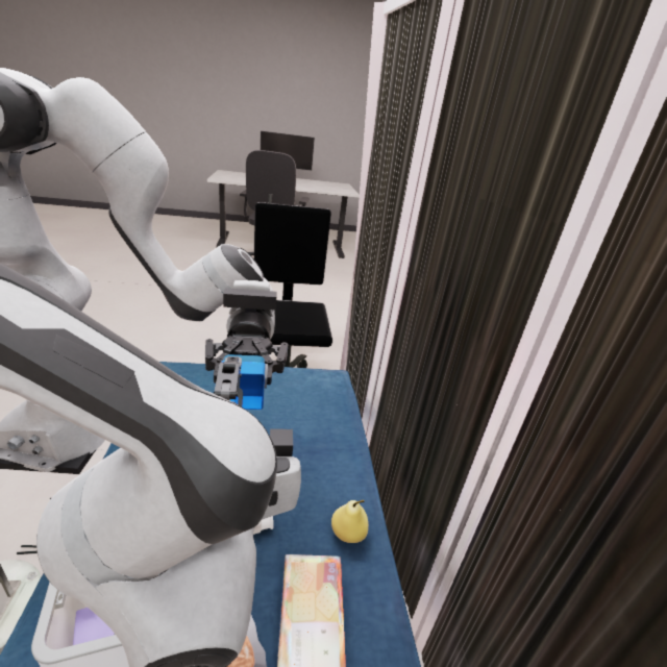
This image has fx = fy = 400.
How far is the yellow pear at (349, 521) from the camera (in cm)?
77.1
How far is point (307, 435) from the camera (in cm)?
101.1
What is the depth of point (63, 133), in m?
0.589
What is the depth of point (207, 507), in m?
0.240
